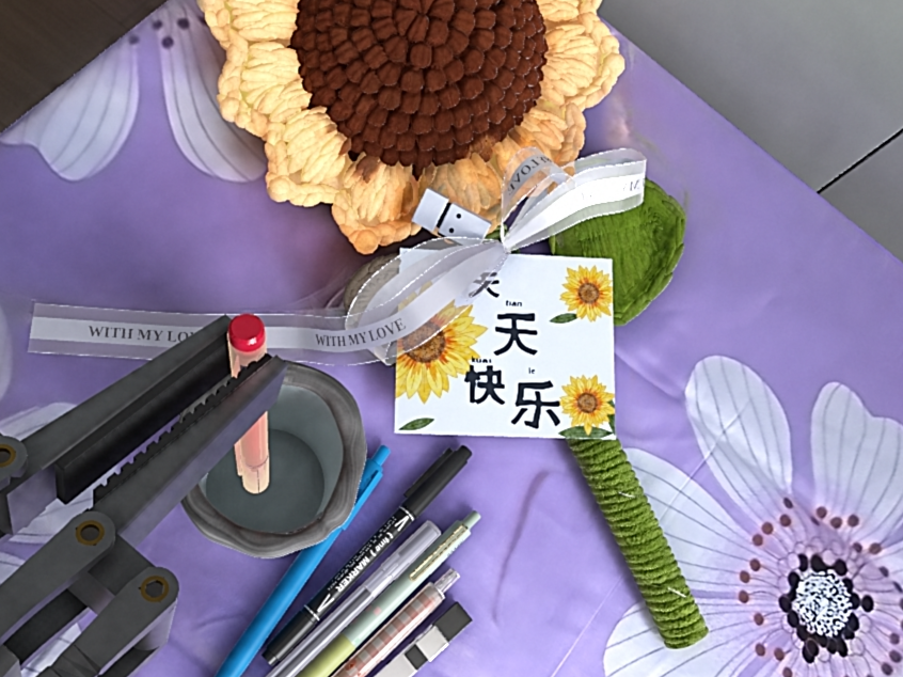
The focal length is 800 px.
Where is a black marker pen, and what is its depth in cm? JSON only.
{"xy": [390, 533], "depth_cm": 38.8}
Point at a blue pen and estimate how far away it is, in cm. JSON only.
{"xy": [310, 561], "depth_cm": 37.8}
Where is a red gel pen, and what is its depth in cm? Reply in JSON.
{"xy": [244, 342], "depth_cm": 21.6}
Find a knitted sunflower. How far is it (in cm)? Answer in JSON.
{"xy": [405, 97], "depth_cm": 38.7}
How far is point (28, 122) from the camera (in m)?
0.418
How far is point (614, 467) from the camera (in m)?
0.401
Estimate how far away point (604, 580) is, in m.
0.413
